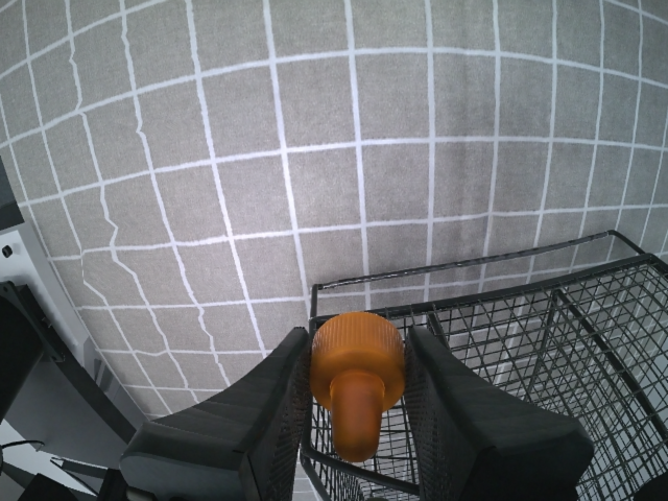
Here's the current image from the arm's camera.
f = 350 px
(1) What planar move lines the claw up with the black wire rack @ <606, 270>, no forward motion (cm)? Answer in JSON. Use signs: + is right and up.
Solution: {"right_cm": 15.3, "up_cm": 0.6}
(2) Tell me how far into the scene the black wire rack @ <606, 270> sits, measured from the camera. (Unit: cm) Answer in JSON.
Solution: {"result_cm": 16.3}
